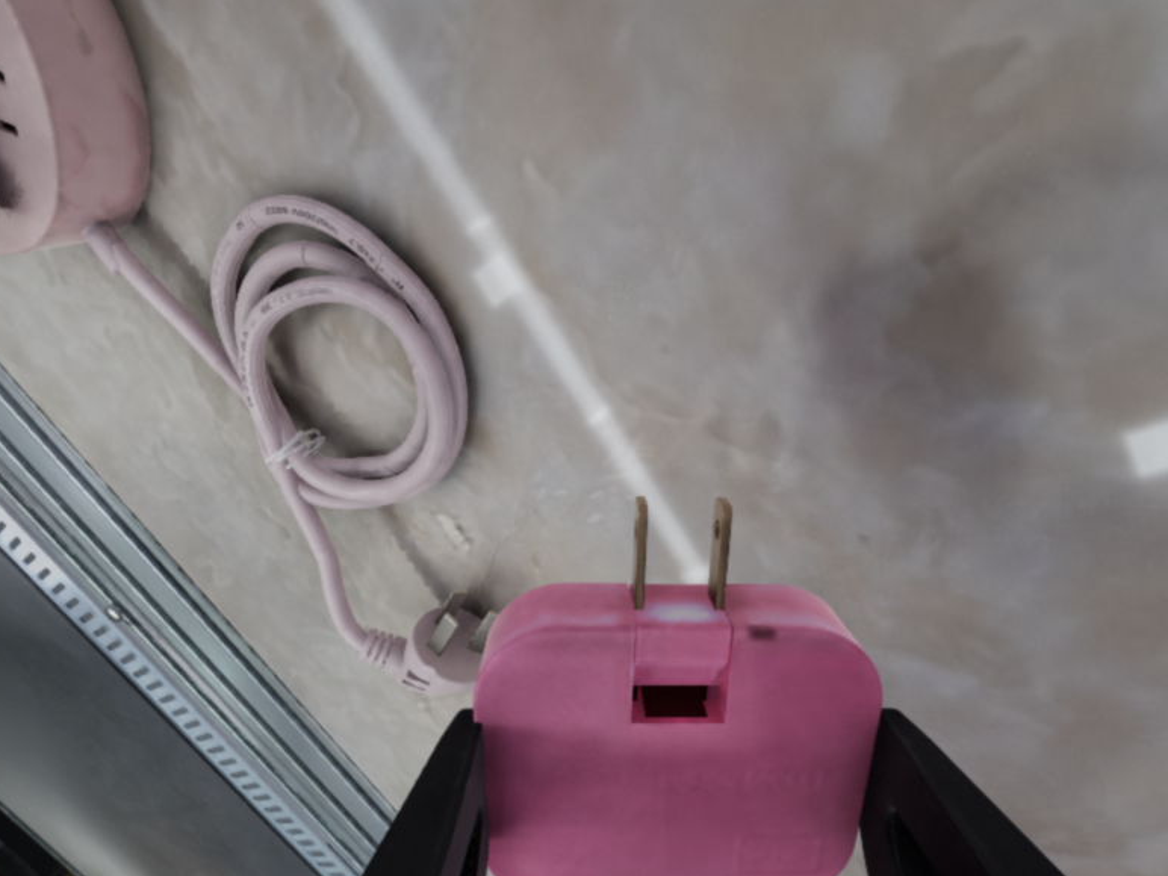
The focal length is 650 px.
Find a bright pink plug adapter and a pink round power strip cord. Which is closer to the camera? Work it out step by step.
Bright pink plug adapter: pixel (651, 737), depth ≈ 10.4 cm
Pink round power strip cord: pixel (368, 283), depth ≈ 18.6 cm
Depths: 10.4 < 18.6
Closer to the camera: bright pink plug adapter
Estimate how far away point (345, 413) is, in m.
0.229
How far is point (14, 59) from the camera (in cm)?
16.7
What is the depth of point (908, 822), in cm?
9.5
